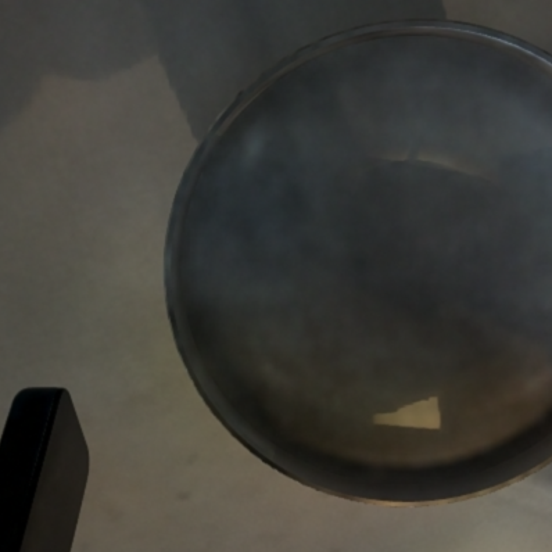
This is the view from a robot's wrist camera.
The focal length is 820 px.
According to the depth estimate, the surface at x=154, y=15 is 22.2 centimetres from the camera.
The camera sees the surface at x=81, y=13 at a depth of 22.3 centimetres.
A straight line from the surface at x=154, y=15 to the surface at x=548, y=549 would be 19.9 centimetres long.
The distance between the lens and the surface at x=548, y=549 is 25.6 centimetres.
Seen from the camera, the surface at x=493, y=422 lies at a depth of 13.2 centimetres.
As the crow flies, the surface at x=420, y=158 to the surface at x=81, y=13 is 13.6 centimetres.
